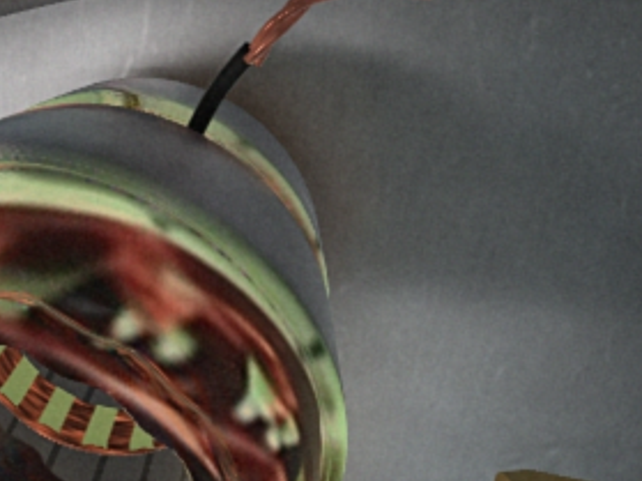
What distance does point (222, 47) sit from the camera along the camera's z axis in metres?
0.176

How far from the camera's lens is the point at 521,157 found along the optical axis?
0.630 feet

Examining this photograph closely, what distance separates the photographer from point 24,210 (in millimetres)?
75

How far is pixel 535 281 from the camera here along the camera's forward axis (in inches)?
8.17

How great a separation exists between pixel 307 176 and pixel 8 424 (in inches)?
4.47

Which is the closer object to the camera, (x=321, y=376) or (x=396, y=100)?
(x=321, y=376)

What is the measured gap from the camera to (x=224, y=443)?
81 mm

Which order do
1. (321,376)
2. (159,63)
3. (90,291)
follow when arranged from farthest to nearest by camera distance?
(159,63) → (321,376) → (90,291)

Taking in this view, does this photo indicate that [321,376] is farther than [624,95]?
No

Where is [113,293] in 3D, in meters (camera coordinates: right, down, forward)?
(-0.025, 0.006, 0.072)

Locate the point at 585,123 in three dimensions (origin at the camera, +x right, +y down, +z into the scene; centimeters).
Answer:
(8.7, -4.0, 18.9)

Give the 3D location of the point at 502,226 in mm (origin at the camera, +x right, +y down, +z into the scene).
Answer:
(61, -6, 200)

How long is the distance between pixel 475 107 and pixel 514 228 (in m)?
0.044

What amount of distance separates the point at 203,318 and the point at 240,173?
0.043 meters

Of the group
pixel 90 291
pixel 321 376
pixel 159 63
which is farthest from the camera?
pixel 159 63

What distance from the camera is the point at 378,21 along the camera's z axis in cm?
17.6

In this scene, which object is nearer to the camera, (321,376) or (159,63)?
(321,376)

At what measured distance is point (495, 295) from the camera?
0.209 m

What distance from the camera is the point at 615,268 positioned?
207 mm

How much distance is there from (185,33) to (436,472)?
0.189 m

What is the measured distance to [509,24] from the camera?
6.97 inches

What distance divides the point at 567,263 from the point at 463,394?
63 millimetres

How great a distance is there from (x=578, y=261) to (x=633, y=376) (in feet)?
0.203
